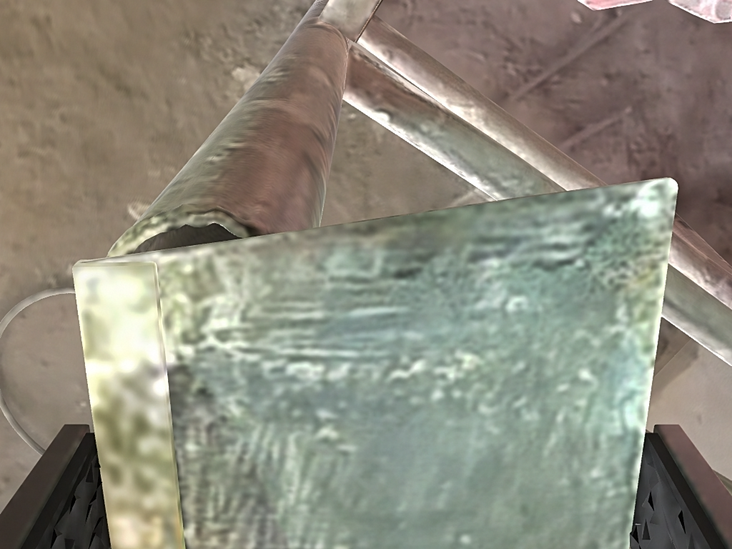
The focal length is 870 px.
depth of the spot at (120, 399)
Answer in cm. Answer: The estimated depth of the spot at (120, 399) from the camera is 13.3 cm.
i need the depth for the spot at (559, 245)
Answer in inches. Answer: In this image, the depth of the spot at (559, 245) is roughly 4.9 in.
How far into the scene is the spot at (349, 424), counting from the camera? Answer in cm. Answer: Relative to the camera, the spot at (349, 424) sits at a depth of 13.6 cm.
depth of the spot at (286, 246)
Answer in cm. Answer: The distance between the lens and the spot at (286, 246) is 12.5 cm.
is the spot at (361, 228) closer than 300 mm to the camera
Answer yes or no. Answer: Yes.
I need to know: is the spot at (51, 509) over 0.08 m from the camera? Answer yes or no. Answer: Yes.
